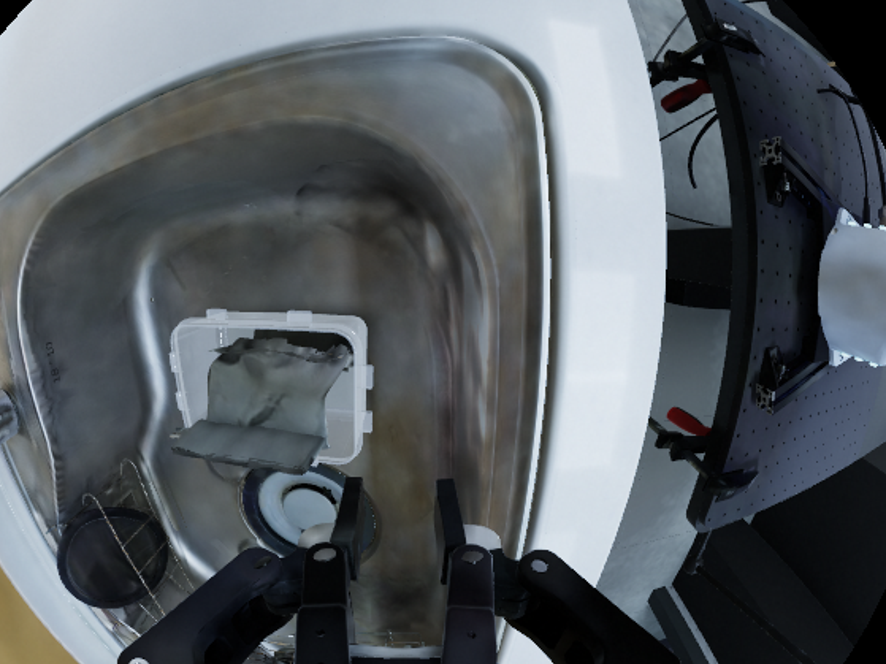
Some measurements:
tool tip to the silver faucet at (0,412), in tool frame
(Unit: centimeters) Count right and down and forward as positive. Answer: (-35.4, -0.3, 3.3)
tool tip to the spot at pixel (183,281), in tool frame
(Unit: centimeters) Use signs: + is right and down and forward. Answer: (-24.2, -7.8, 23.3)
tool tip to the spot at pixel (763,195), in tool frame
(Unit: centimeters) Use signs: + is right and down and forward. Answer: (35.6, -19.2, 13.3)
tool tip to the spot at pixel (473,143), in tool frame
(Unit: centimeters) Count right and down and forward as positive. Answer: (3.1, -14.5, 4.5)
